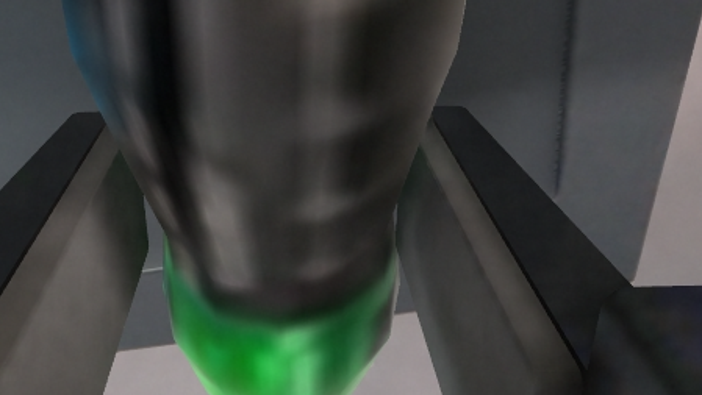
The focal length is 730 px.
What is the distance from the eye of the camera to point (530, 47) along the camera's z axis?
11.8 cm

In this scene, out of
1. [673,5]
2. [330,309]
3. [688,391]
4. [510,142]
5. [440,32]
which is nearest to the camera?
[688,391]

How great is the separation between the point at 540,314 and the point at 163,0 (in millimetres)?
32

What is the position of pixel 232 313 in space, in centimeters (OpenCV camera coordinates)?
(-1.3, 1.3, 8.0)

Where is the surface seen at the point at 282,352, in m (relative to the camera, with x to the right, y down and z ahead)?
(-0.008, 0.018, 0.084)

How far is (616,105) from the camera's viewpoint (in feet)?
0.42

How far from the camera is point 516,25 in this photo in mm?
114

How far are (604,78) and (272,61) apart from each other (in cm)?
9.0

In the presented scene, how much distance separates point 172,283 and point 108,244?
19 millimetres

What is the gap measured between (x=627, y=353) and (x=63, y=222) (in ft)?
0.14

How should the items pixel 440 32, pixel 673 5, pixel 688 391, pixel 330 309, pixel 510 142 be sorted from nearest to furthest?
1. pixel 688 391
2. pixel 440 32
3. pixel 330 309
4. pixel 673 5
5. pixel 510 142

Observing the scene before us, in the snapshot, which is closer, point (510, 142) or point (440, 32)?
point (440, 32)

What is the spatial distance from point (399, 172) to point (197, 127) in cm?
2.3

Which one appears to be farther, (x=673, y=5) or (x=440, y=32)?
(x=673, y=5)

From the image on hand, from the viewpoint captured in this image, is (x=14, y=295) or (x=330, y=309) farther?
(x=330, y=309)

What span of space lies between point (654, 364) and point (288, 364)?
0.183 feet

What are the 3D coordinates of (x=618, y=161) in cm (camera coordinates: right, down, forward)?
(4.9, -0.7, 14.0)

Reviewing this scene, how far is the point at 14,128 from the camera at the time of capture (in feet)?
0.40

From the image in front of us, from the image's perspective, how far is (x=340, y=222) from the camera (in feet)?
0.22

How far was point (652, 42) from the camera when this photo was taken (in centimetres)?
11.9

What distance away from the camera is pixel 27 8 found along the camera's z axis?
4.09 inches

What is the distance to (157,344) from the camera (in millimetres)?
182

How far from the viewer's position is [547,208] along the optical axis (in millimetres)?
63
